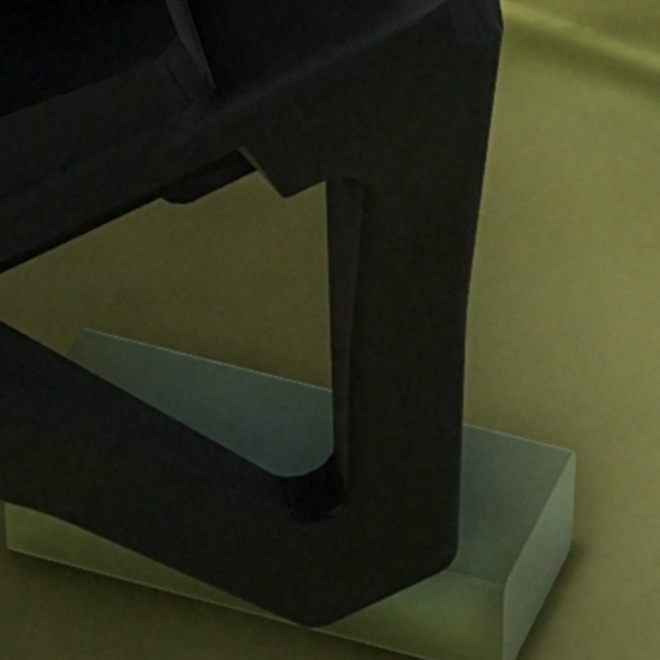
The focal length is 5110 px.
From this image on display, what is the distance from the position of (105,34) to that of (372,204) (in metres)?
0.028

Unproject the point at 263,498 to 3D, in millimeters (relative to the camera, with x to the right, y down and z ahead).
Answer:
(-5, 14, 416)

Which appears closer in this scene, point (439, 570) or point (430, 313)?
point (430, 313)

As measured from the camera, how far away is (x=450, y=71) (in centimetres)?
36.8

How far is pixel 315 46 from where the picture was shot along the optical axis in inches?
14.38

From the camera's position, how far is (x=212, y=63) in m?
0.368

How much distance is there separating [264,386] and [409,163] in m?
0.081

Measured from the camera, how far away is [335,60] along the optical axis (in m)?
0.364

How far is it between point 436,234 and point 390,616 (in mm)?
64

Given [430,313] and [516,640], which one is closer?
[430,313]

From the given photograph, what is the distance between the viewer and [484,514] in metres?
0.444

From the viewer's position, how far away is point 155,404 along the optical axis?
455 millimetres

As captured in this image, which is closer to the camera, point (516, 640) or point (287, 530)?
point (287, 530)

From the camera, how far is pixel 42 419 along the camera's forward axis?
15.53 inches

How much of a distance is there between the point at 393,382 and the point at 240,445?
0.153 ft

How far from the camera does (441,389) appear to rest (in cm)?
40.9

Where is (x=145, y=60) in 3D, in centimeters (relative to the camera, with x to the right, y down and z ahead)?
(-1.3, -1.9, 36.1)

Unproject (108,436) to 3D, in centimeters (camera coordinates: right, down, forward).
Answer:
(-1.7, 0.8, 40.1)

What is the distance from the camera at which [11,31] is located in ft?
1.212

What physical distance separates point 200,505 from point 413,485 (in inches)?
0.72
